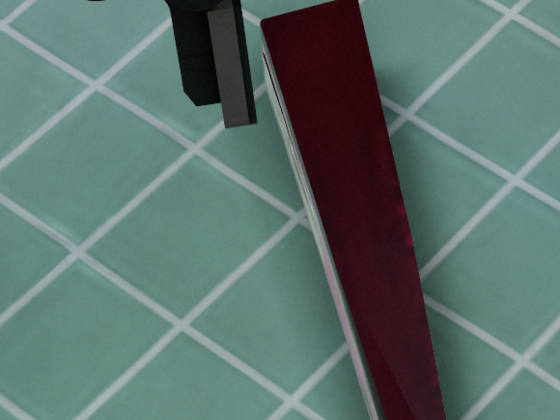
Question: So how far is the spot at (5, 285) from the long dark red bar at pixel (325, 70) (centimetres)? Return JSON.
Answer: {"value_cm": 10.3}

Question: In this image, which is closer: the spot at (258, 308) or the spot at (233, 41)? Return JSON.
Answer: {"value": "spot at (233, 41)"}

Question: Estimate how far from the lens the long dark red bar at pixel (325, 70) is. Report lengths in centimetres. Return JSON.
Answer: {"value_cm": 68.6}

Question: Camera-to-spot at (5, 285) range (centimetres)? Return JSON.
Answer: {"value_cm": 68.4}

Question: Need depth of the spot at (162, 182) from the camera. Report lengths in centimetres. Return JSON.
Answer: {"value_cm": 70.2}

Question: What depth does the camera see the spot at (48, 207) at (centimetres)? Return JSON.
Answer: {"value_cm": 70.0}

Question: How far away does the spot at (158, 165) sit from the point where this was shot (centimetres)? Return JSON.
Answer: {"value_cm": 70.6}

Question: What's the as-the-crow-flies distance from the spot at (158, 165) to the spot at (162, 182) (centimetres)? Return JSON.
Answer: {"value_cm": 0.6}

